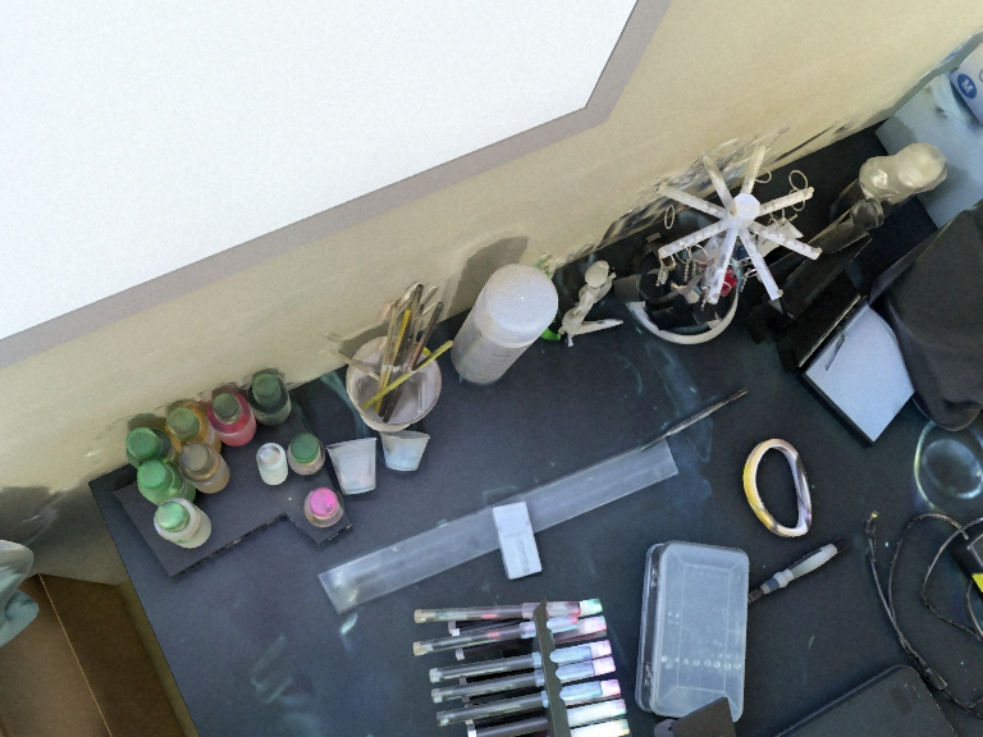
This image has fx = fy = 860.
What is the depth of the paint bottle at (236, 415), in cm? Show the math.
True span ~ 3.7 cm
Edges: (213, 428), (250, 409)
Span in the image = sqrt((250 - 213)**2 + (428 - 409)**2) = 42 px
Depth = focal length * true span / span in the image = 860 * 3.7 / 42 = 75.8 cm
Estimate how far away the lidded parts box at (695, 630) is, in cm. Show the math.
True span ~ 10.4 cm
Edges: (640, 626), (746, 634)
Span in the image = sqrt((746 - 640)**2 + (634 - 626)**2) = 106 px
Depth = focal length * true span / span in the image = 860 * 10.4 / 106 = 84.4 cm
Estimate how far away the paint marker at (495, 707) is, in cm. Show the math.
True span ~ 9.7 cm
Edges: (436, 718), (547, 698)
Span in the image = sqrt((547 - 436)**2 + (718 - 698)**2) = 113 px
Depth = focal length * true span / span in the image = 860 * 9.7 / 113 = 73.8 cm
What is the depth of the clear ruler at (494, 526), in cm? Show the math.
True span ~ 39.0 cm
Edges: (327, 594), (671, 455)
Span in the image = sqrt((671 - 327)**2 + (594 - 455)**2) = 371 px
Depth = focal length * true span / span in the image = 860 * 39.0 / 371 = 90.4 cm
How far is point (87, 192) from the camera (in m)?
0.41
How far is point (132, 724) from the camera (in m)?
1.18
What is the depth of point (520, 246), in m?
0.85
